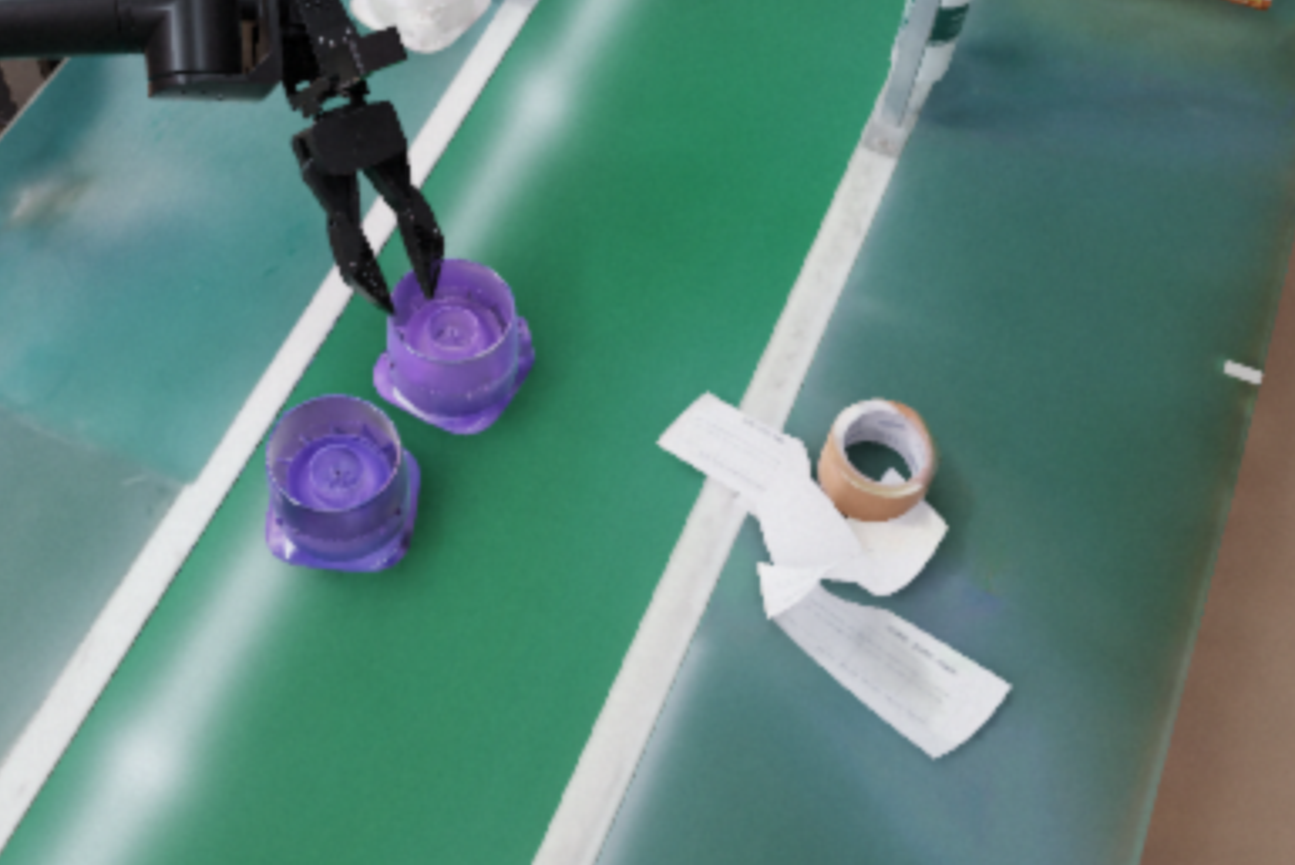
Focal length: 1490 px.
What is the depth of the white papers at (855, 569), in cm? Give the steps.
Actual size ≈ 39.4 cm
Edge pixels: (683, 414), (1002, 701)
Size in pixels = √((1002 - 683)² + (701 - 414)²) = 429 px
Depth = focal length · actual size / size in pixels = 1490 · 39.4 / 429 = 136.8 cm
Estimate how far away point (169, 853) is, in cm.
122.3
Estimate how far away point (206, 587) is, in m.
1.34
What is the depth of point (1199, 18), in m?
1.74
